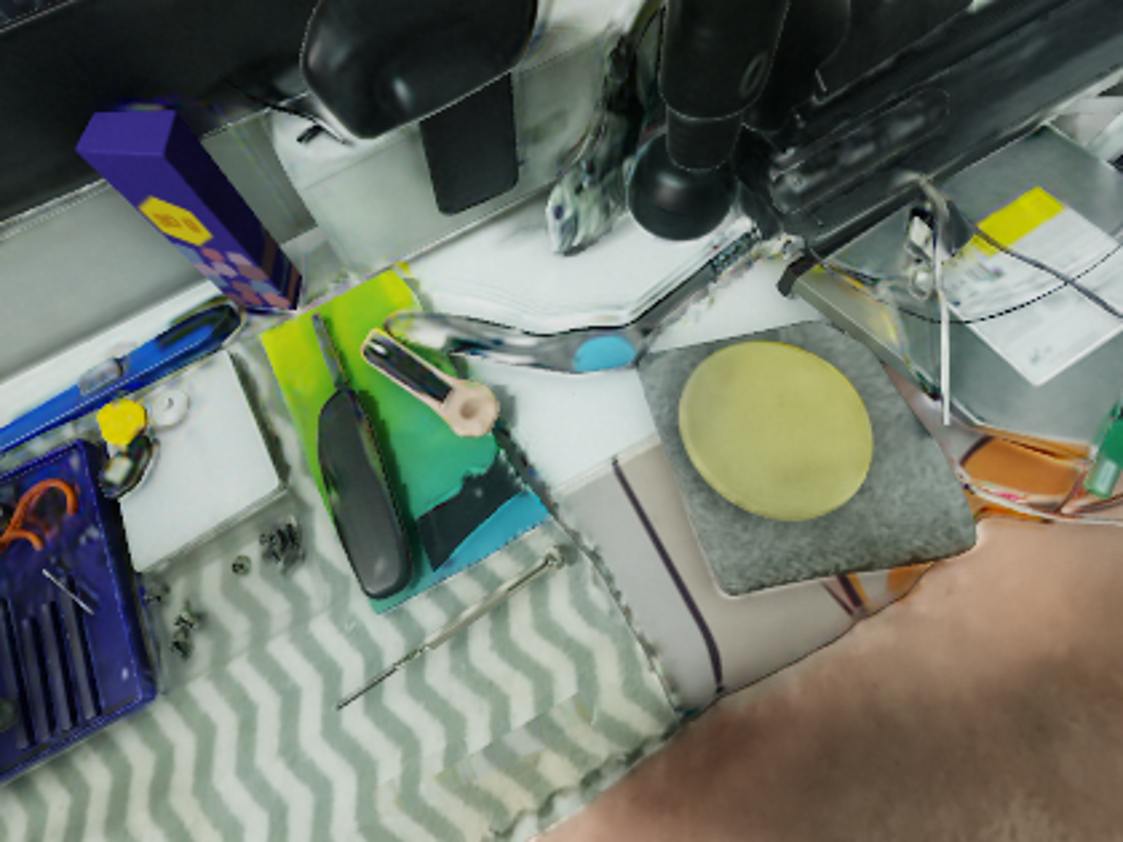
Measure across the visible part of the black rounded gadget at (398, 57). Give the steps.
Actual span: about 6.7 cm
Edges: (302, 45), (510, 71)
Apparent span = sqrt((510 - 302)^2 + (71 - 45)^2) = 210 px
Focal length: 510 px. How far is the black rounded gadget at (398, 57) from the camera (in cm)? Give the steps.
Distance = focal length * actual span / apparent span = 510 * 6.7 / 210 = 16.3 cm
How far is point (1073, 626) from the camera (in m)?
0.17
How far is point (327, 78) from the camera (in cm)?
15.7
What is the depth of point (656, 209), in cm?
23.2
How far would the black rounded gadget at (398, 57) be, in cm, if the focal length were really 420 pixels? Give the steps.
Distance = focal length * actual span / apparent span = 420 * 6.7 / 210 = 13.4 cm
